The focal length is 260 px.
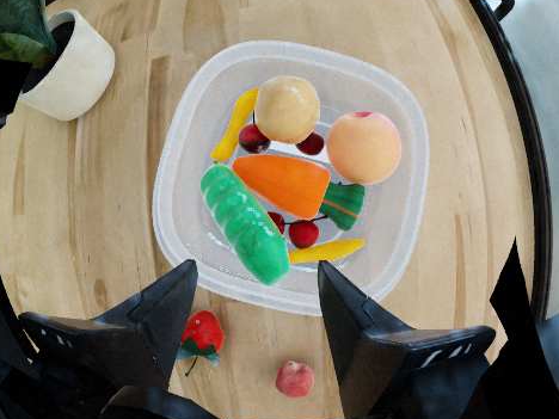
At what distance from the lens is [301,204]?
161mm

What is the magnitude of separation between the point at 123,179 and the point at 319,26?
0.23 meters

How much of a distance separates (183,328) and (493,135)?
1.052 ft

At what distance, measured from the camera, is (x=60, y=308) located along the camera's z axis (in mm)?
194

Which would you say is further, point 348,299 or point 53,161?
point 53,161

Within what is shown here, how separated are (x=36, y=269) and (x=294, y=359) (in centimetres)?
29.1

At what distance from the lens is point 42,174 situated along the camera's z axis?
19.8cm

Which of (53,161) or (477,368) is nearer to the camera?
(477,368)

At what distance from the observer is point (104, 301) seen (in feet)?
0.64

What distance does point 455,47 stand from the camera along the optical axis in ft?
0.69

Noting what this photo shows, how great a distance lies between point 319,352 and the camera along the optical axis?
197 millimetres

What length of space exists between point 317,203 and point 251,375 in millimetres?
160

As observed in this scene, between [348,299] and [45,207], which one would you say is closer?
[348,299]

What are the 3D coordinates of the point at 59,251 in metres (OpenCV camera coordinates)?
(-0.225, 0.041, 0.196)

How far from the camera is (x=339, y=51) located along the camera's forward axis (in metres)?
0.21

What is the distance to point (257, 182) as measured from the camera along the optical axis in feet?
0.55

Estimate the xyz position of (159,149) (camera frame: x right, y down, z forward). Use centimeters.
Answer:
(-10.1, -5.1, 20.1)
